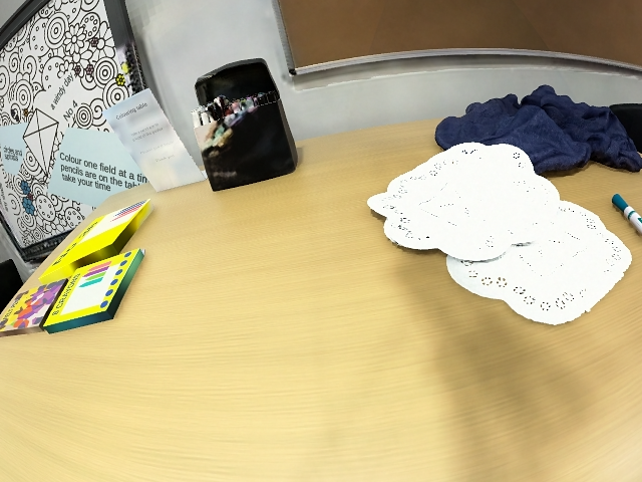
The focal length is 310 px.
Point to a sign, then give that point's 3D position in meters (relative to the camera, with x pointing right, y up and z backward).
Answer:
(150,143), at (-0.434, 0.250, -0.674)

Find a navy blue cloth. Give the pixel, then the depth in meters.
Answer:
[583,140], 0.464 meters

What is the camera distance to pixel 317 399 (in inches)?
8.28

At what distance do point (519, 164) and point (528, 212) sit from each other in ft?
0.381

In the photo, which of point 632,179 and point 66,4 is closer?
point 632,179

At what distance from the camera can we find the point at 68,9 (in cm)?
53.6

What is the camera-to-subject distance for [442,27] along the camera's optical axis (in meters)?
0.642

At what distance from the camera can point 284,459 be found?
17.3 cm

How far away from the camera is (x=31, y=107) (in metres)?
0.701

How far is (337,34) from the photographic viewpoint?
66.9 centimetres

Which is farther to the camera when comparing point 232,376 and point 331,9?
point 331,9

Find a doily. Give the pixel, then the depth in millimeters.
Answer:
(519, 213), 331 millimeters

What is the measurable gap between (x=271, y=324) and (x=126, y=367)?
6.68 inches

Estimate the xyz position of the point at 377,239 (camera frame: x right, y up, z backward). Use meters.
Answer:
(0.068, 0.002, -0.362)

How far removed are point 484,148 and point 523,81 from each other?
583 millimetres

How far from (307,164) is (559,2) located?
3.152 feet

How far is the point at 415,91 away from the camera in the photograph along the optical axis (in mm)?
766

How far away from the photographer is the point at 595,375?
0.504ft

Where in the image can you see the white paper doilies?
[585,266]

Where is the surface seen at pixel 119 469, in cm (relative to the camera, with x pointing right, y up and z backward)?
(-16.8, -19.0, -16.6)

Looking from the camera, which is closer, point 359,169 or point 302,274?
point 302,274
